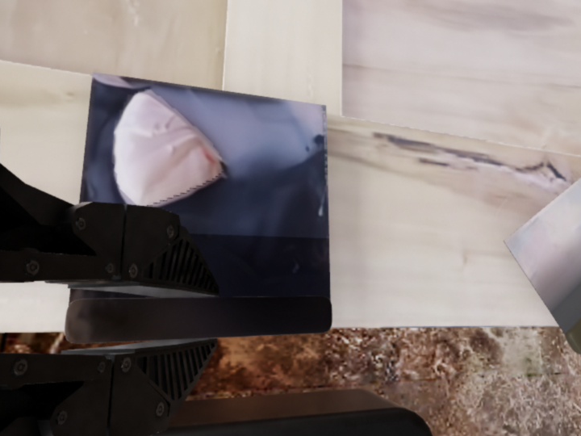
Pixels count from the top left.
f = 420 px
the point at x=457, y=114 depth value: 31.5 cm.
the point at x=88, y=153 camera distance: 22.4 cm.
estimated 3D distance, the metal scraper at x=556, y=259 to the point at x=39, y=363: 29.5 cm.
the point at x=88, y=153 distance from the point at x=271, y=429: 51.9 cm.
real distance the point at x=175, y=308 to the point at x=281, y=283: 5.2 cm.
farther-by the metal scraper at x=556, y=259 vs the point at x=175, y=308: 6.0 cm.
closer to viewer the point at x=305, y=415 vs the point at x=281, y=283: The point at x=281, y=283.
